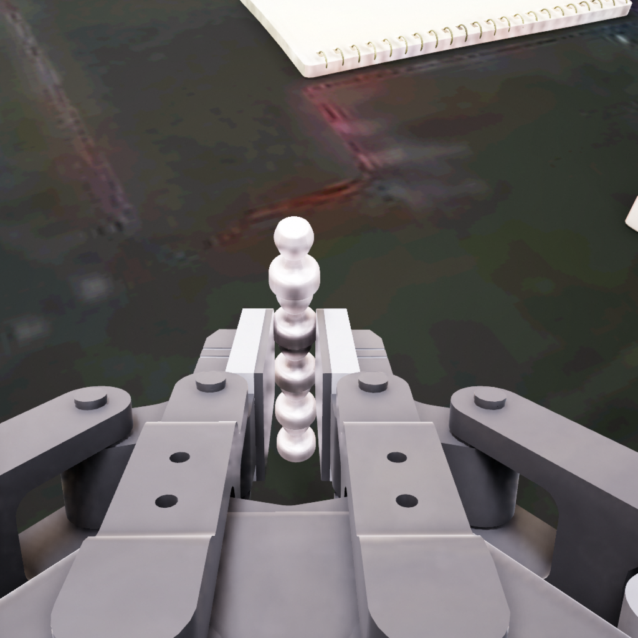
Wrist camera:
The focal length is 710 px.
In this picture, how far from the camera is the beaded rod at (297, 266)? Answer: about 6 in
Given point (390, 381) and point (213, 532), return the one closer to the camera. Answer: point (213, 532)
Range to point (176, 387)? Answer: about 5 in
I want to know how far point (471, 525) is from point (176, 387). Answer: about 2 in
